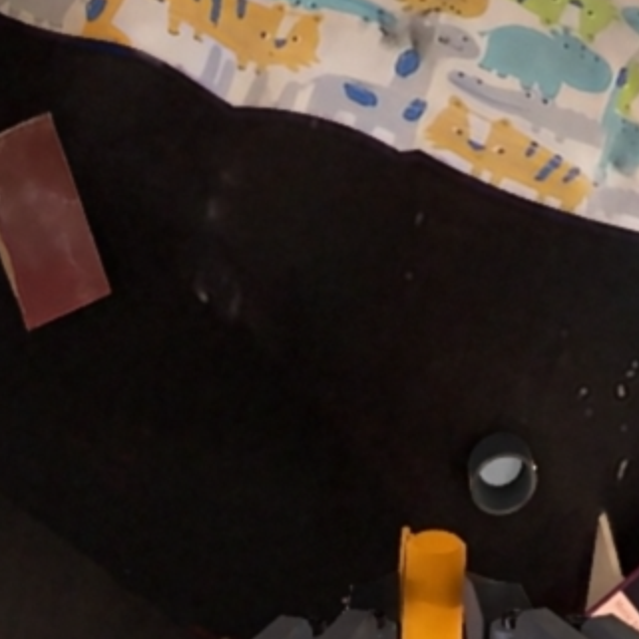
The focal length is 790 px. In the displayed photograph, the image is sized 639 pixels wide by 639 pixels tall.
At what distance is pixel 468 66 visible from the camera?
0.248m

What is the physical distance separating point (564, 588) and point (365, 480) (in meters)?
0.097

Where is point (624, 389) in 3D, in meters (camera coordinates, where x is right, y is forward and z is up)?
(0.113, 0.278, -0.025)

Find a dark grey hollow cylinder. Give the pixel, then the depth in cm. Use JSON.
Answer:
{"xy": [504, 484], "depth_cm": 28.0}

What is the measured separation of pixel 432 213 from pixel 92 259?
0.114 metres

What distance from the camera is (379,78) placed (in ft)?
0.813

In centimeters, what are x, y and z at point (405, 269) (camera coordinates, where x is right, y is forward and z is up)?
(2.9, 26.4, 1.7)

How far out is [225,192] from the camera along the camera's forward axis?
25.6 centimetres

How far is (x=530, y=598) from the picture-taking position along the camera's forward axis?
11.62 inches

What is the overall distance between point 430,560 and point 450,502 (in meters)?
0.082

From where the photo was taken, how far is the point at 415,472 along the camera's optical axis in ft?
0.919

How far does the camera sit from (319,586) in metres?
0.288

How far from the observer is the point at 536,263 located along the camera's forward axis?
0.266 meters

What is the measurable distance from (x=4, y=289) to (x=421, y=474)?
0.162m

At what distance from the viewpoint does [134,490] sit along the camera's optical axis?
0.276m
